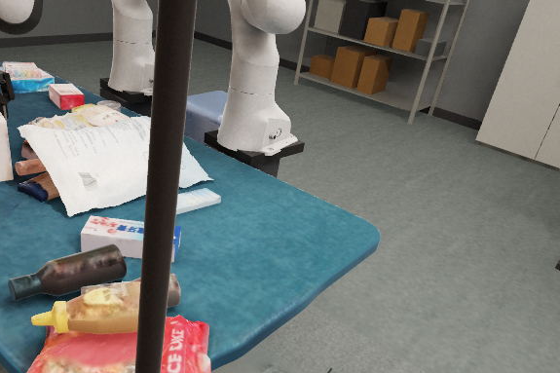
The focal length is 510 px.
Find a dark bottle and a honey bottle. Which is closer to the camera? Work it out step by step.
Dark bottle: pixel (54, 275), depth ≈ 69.6 cm
Honey bottle: pixel (108, 307), depth ≈ 62.2 cm
Compare the depths: 62.2 < 69.6
Closer to the camera: honey bottle
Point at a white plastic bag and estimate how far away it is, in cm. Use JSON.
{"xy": [100, 155], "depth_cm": 98.0}
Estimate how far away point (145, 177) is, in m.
1.004
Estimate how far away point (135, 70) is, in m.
1.486
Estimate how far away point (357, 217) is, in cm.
106.3
